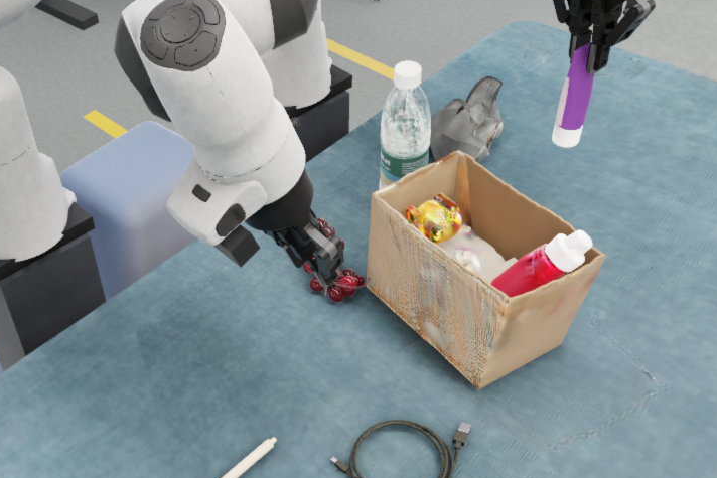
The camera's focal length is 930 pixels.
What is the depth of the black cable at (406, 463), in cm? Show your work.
Actual size ≈ 13.0 cm
Edge pixels: (331, 460), (455, 465)
Apparent size = √((455 − 331)² + (465 − 460)²) = 124 px
Depth = focal length × actual size / apparent size = 930 × 13.0 / 124 = 97.5 cm
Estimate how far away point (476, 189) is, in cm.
111.0
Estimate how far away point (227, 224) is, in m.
0.81
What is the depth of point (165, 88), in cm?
71.0
